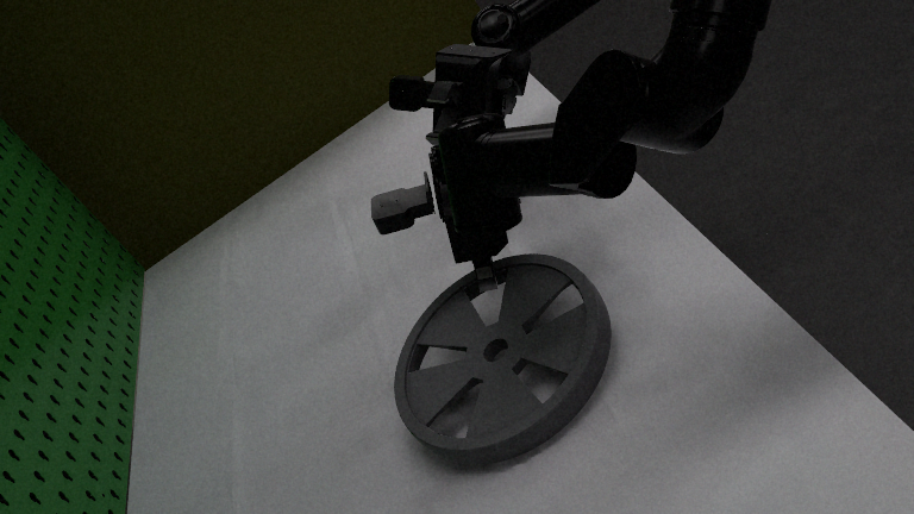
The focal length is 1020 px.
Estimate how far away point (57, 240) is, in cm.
197.1
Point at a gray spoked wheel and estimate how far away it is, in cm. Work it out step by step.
Pixel: (519, 430)
Endpoints: (420, 443), (586, 276)
Span in the image = sqrt((586 - 420)**2 + (443 - 276)**2) = 235 px
True span ~ 28.5 cm
Distance = focal length * true span / span in the image = 1020 * 28.5 / 235 = 123.7 cm
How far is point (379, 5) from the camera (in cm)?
217.4
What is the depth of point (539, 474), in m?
1.14
